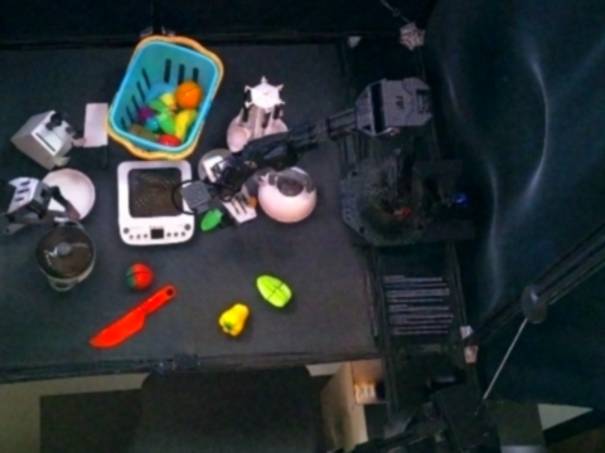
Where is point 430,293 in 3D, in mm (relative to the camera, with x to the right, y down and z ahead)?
(271, 143, 1932)

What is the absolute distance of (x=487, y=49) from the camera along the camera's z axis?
69.71 inches

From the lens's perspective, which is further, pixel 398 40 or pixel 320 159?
pixel 398 40

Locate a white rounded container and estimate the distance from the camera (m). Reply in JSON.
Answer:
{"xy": [279, 206], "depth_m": 1.900}

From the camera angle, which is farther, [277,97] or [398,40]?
[398,40]

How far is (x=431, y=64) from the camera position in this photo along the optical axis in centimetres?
211.6

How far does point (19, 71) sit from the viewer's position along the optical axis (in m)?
1.992

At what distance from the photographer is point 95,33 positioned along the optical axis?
2.032 meters

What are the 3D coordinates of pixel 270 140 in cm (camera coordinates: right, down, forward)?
(-5.9, -15.9, 167.8)

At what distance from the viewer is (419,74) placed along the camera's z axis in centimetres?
210.6

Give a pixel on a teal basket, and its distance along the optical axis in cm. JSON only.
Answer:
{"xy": [156, 50], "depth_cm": 193.4}

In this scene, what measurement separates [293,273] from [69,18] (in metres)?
0.735

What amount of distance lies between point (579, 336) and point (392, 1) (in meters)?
0.895

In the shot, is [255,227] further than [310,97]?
No

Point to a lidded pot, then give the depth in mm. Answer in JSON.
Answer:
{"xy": [58, 258], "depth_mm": 1778}

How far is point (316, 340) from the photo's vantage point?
1860mm

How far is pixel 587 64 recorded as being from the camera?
1.380 m

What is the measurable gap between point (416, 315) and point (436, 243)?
0.172m

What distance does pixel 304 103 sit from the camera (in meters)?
2.059

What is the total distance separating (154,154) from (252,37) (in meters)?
0.425
